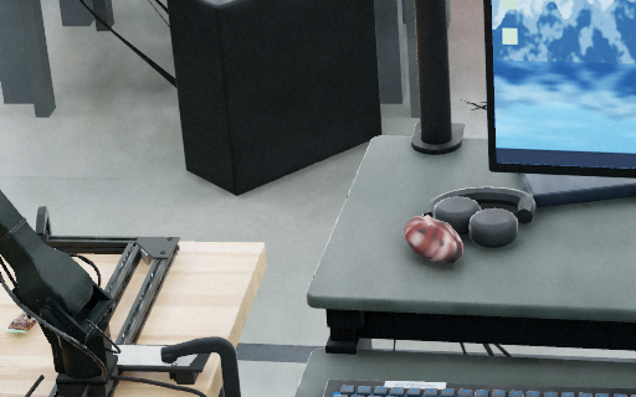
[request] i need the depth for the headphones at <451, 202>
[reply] Approximately 230 cm.
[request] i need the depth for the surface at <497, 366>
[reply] Approximately 218 cm.
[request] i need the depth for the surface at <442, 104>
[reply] Approximately 248 cm.
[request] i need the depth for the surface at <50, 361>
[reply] Approximately 238 cm.
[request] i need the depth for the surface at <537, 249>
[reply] Approximately 224 cm.
